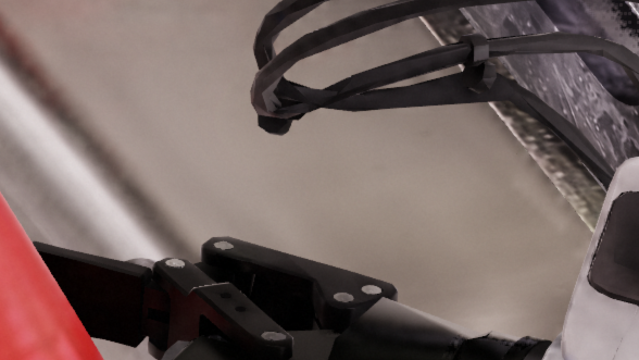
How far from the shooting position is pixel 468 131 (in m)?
1.529

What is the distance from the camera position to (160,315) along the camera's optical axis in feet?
4.813

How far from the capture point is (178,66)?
152.9cm

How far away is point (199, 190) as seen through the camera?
1.561 metres

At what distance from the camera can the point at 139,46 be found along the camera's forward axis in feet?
5.008

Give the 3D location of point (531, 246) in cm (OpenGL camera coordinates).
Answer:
(6.3, -2.0, -155.5)

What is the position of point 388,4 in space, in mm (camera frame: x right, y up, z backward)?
(17, 43, -1299)

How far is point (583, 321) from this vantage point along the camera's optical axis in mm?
1364

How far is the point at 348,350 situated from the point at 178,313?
0.090 metres

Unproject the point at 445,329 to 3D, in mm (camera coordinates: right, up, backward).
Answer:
(33, -39, -1386)

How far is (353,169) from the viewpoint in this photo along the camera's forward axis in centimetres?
154.6

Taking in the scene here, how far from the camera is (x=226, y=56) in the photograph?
1.524 metres

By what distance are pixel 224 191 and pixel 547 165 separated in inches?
3.88

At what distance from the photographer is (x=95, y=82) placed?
153.8 centimetres
